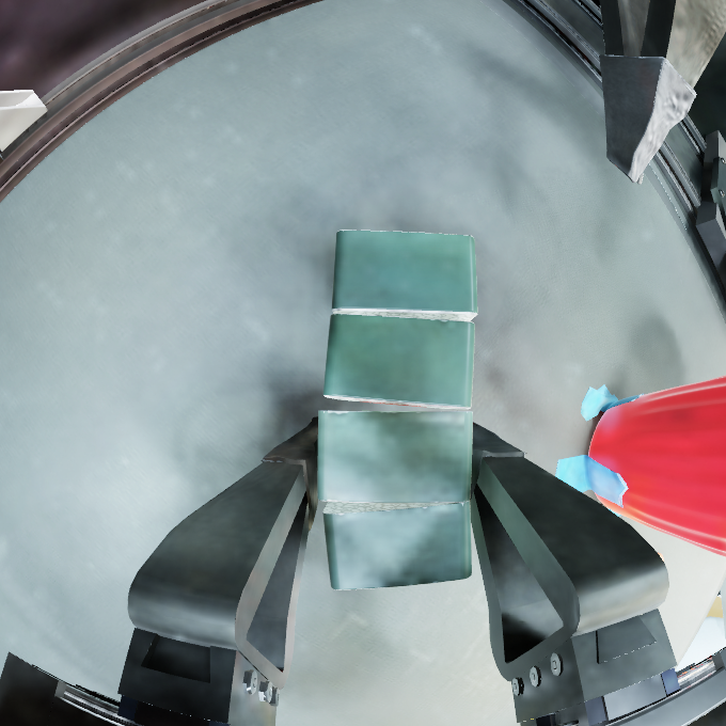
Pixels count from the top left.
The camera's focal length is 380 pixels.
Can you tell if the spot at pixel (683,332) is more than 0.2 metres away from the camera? Yes
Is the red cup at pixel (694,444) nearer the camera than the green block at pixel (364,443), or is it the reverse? The green block
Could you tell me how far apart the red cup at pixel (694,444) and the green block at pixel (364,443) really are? 0.145 metres
